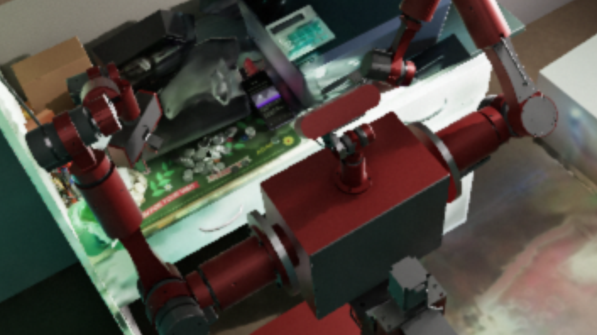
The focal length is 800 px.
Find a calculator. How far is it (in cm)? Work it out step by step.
Location: (308, 26)
Opposite edges: (277, 43), (322, 21)
Size in the image = √((322 − 277)² + (43 − 21)²) = 50 px
Actual size ≈ 13.1 cm
Distance from the camera = focal length × actual size ÷ size in the image = 800 × 13.1 ÷ 50 = 209.6 cm
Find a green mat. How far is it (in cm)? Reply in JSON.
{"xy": [166, 175], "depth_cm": 200.0}
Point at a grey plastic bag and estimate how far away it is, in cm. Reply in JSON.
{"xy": [207, 65], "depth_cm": 212.3}
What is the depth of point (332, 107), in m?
1.358
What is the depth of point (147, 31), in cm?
212.9
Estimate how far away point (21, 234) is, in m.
2.675
